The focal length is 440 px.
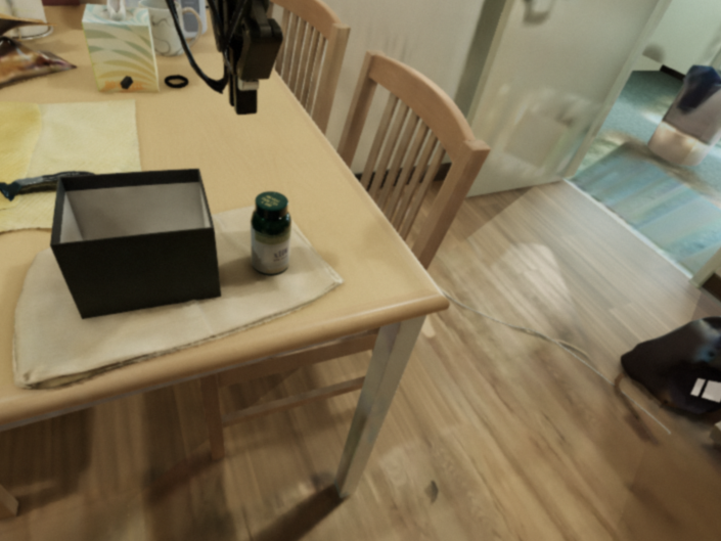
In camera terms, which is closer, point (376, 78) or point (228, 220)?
point (228, 220)

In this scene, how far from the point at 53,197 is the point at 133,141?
191 mm

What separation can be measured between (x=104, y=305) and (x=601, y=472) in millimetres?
1402

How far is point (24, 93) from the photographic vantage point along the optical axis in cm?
84.6

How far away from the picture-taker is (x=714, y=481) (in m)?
1.339

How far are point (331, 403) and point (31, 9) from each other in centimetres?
123.2

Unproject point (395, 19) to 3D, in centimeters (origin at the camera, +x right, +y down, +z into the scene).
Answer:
(13.2, -95.8, 171.1)

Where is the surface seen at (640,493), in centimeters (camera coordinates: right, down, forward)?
(81.1, 64.6, 127.3)

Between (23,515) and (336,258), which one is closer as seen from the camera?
(336,258)

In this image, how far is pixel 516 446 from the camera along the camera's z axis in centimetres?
132.0

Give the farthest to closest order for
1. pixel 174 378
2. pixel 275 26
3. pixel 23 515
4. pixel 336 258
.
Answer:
pixel 23 515 > pixel 336 258 > pixel 174 378 > pixel 275 26

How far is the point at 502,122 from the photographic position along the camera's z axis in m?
2.042

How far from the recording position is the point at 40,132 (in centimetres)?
75.1

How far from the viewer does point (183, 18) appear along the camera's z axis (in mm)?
1146

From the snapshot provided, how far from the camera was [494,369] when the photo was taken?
1519 mm

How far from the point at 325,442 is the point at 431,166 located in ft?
2.648

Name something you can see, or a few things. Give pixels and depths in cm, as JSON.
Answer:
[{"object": "black box", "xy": [164, 252], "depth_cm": 47.1}, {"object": "bottle", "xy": [277, 231], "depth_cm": 53.7}, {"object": "patterned tissue box", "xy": [111, 47], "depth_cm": 85.1}, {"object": "chair", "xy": [447, 200], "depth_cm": 81.7}, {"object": "rucksack", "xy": [706, 346], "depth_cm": 141.0}]

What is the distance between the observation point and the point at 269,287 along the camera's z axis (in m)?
0.570
